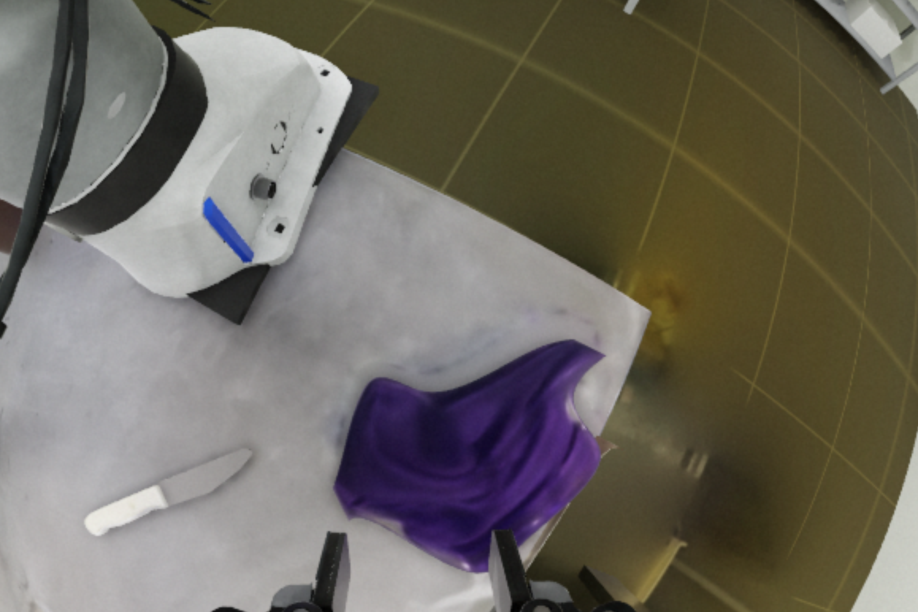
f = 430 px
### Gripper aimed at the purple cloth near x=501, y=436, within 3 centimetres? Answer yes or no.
No.

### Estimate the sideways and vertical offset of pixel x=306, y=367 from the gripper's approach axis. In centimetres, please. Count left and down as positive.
(7.1, -2.8)

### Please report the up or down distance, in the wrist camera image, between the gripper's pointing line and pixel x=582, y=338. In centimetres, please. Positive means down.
-4.6

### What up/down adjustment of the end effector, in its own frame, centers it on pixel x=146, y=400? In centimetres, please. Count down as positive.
-0.1

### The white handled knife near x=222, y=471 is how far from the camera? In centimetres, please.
26.4

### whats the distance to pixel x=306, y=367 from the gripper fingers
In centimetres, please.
15.9

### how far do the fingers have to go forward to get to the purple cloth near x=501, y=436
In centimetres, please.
11.8

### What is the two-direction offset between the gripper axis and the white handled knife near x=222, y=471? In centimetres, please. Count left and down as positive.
(13.1, 4.1)

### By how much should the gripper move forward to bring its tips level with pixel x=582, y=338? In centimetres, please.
14.4

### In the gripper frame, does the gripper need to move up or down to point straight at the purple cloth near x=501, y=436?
down

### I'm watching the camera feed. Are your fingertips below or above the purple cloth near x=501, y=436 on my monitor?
Below.

